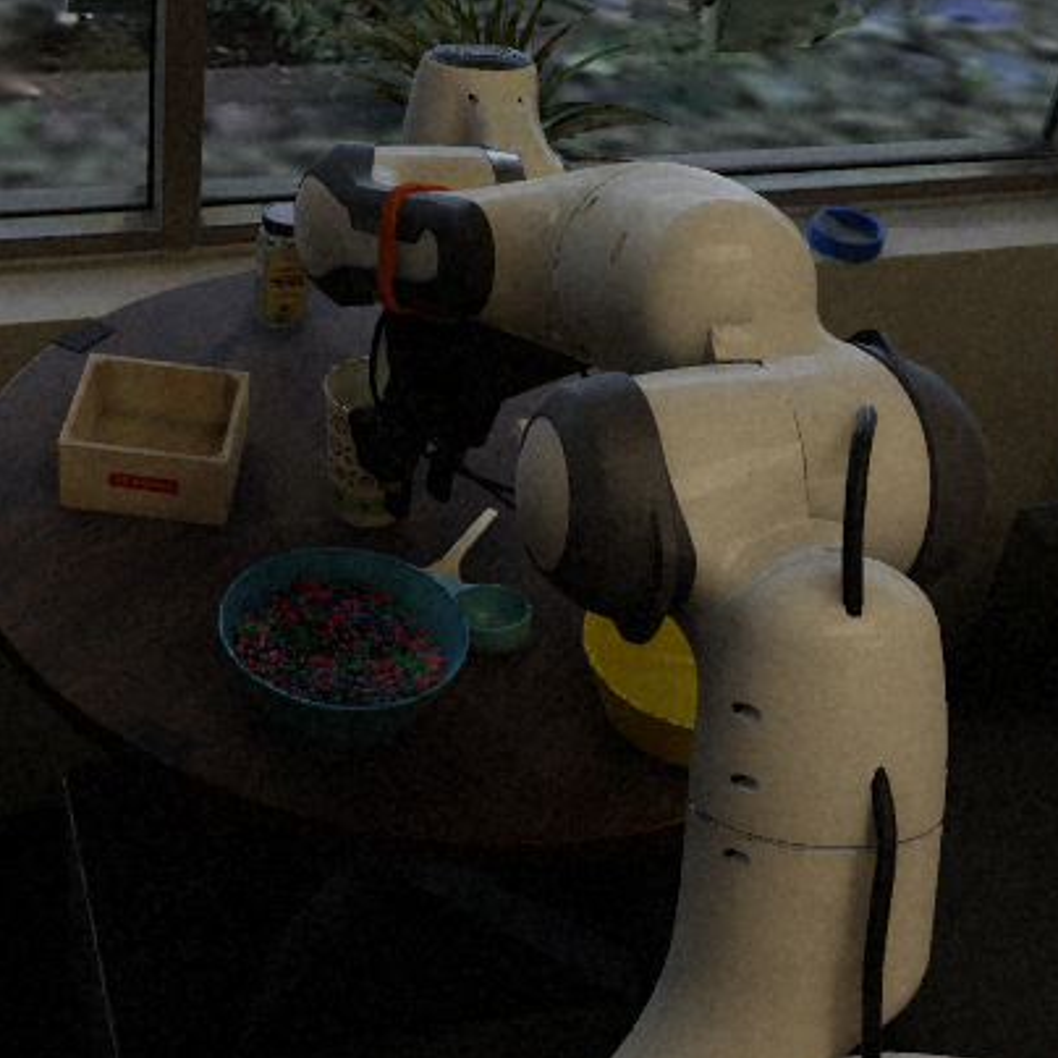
(1) Looking at the wooden box, how wide is it? (Unit: meters)
Solution: approx. 0.14 meters
(2) Work out which of the jar at (278,273) and the wooden box is closer to the camera.
Solution: the wooden box
(3) i need the depth for the potted green plant at (574,124)
(Unit: meters)
Solution: approx. 2.12 meters
(4) Can you tell how far the blue bowl at (454,640) is from the camera? (Unit: meters)
Solution: approx. 1.36 meters
